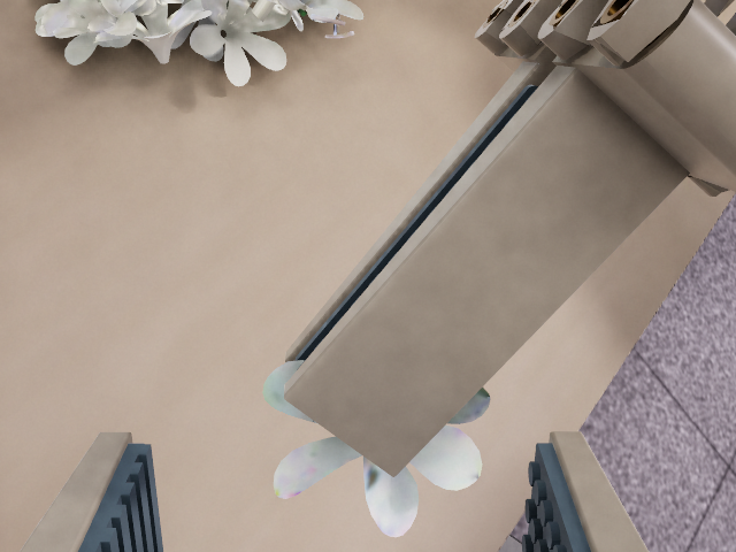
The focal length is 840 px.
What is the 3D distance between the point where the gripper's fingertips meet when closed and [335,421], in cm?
0.9

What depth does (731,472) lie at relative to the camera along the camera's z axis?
1.441m

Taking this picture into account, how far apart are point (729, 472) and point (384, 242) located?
4.893 feet

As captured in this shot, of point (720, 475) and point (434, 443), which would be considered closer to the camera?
point (434, 443)

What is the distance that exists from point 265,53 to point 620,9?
18.0 cm

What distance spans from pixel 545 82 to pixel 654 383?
55.00 inches

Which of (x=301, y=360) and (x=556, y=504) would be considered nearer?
(x=556, y=504)

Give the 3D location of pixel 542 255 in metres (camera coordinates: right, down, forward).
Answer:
(0.023, -0.003, 0.110)

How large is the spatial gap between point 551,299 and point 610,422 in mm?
1296

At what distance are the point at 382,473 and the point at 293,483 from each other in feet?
0.046

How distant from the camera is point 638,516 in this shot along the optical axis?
1.306 m

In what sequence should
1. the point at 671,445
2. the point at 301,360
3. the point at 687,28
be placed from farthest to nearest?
the point at 671,445 → the point at 301,360 → the point at 687,28

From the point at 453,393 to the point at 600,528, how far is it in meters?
0.029

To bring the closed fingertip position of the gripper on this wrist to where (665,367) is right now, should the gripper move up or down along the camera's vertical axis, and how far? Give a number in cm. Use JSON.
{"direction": "down", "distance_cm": 12.7}

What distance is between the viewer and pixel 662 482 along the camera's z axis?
1353 mm

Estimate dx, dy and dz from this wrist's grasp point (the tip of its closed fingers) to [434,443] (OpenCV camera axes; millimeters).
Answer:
(14, -3, 16)

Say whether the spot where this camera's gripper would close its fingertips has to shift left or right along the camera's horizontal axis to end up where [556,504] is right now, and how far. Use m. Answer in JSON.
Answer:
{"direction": "right", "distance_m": 0.026}

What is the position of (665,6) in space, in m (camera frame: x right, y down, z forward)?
(0.029, -0.026, 0.081)

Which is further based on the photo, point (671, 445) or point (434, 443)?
point (671, 445)

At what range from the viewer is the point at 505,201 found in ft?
0.352

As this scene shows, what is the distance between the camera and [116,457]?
0.350 feet

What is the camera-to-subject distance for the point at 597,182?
0.351 ft

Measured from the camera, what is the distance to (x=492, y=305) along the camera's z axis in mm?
112

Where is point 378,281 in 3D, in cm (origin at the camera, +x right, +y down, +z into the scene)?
(0.1, 0.1, 11.4)

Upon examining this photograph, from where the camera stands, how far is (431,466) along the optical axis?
13.4cm

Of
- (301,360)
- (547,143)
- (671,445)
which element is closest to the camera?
(547,143)

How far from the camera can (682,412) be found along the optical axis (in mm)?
1424
